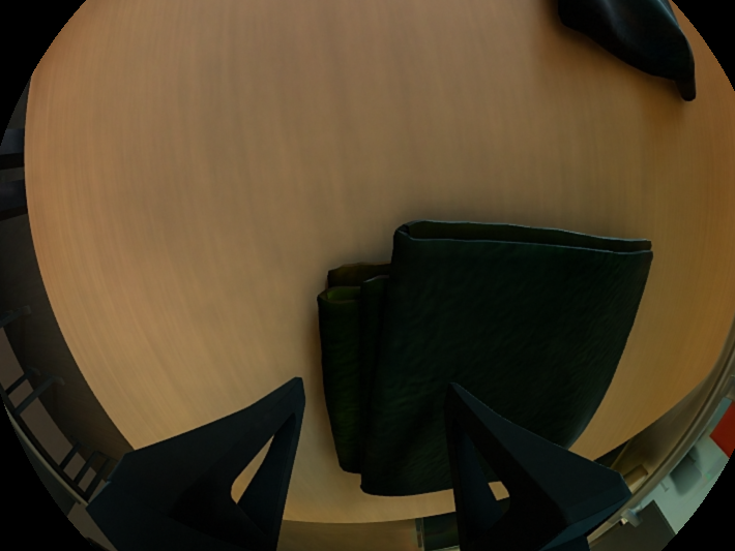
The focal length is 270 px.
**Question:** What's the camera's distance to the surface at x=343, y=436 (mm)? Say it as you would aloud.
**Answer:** One hundred thirty-five millimetres

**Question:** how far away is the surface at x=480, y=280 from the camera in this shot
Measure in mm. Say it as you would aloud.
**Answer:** Ninety-three millimetres

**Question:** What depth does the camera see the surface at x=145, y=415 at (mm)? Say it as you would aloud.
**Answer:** One hundred sixty-four millimetres

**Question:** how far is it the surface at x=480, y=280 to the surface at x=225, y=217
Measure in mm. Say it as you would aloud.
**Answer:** One hundred eleven millimetres

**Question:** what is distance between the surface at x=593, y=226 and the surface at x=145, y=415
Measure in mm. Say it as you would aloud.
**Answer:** Three hundred fifty-five millimetres

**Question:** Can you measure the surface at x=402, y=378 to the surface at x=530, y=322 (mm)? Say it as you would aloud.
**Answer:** Fifty-eight millimetres

